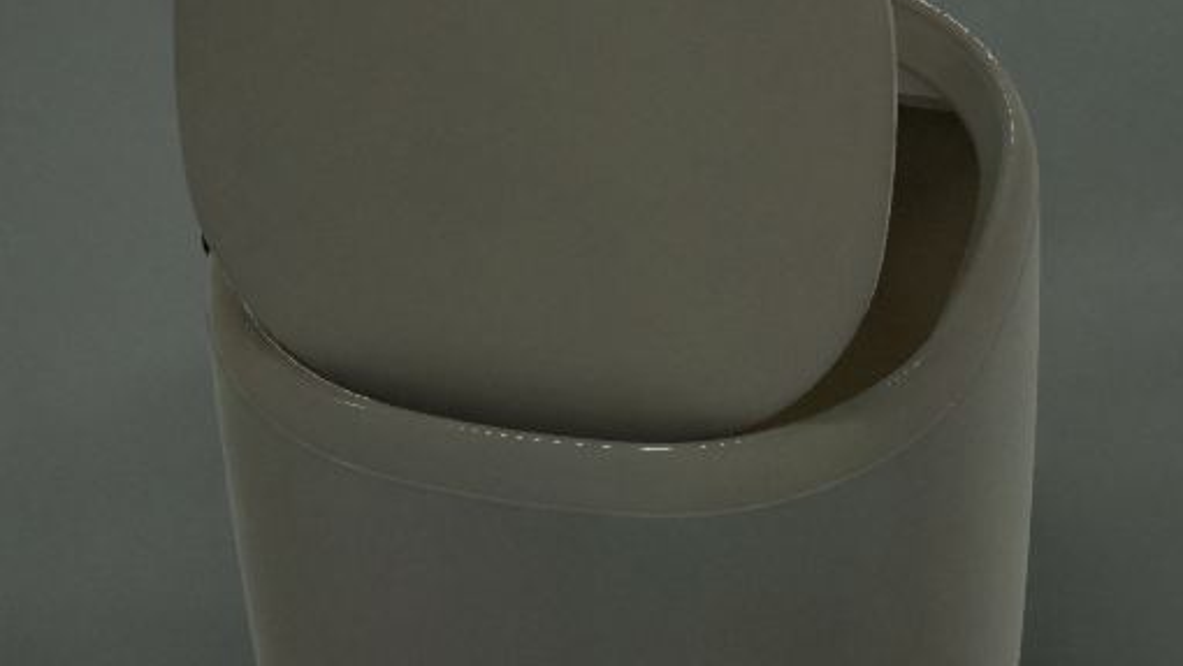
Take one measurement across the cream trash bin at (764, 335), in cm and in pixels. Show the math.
Actual size ≈ 13.9 cm
Edge pixels: (190, 200), (1038, 200)
Size in the image = 1038 - 190 = 848 px
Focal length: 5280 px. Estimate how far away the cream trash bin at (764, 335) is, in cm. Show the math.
Depth = focal length × actual size / size in the image = 5280 × 13.9 / 848 = 86.5 cm
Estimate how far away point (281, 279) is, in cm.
82.7
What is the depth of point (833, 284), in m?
0.801
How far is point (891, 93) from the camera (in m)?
0.786
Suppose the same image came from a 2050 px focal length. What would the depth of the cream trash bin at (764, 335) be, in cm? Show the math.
Depth = focal length × actual size / size in the image = 2050 × 13.9 / 848 = 33.6 cm
